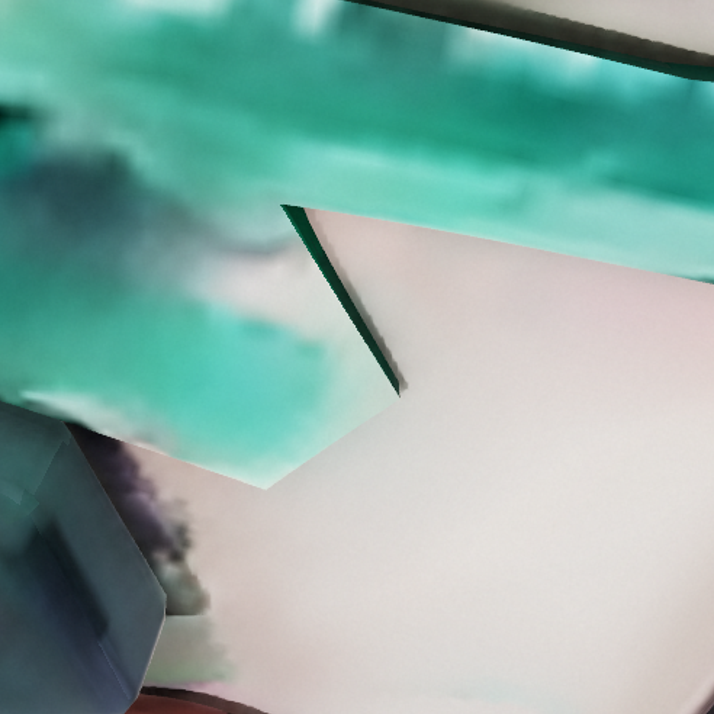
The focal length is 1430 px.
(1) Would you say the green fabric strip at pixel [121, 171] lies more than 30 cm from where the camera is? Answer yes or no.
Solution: no
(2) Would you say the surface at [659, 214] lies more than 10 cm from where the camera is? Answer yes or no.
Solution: yes
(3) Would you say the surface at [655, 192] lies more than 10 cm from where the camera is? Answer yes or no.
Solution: yes
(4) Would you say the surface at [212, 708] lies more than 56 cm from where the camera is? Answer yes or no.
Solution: no
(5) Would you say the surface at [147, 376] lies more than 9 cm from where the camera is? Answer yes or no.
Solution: yes
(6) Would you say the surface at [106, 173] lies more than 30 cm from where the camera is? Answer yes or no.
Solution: no
